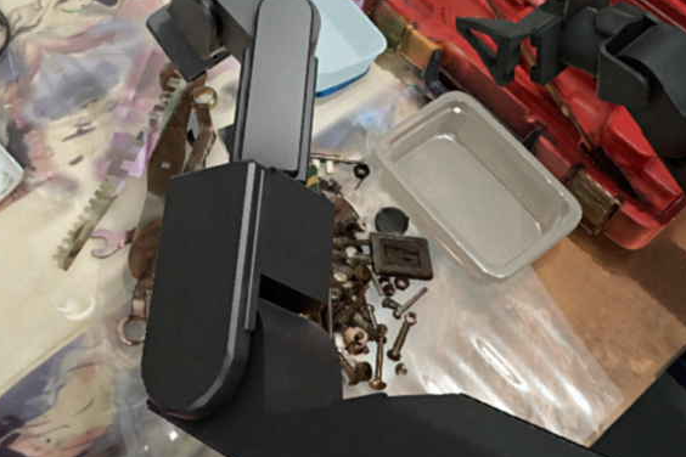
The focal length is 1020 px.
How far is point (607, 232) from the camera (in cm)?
98.5
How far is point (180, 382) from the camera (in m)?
0.631
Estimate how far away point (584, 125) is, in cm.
106.7
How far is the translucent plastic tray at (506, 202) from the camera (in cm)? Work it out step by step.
True span: about 18.3 cm
Opposite edges: (403, 120), (539, 256)
Apparent span = sqrt((539 - 403)^2 + (256 - 120)^2) = 192 px
Distance from the camera = focal length * true span / apparent span = 1020 * 18.3 / 192 = 97.2 cm
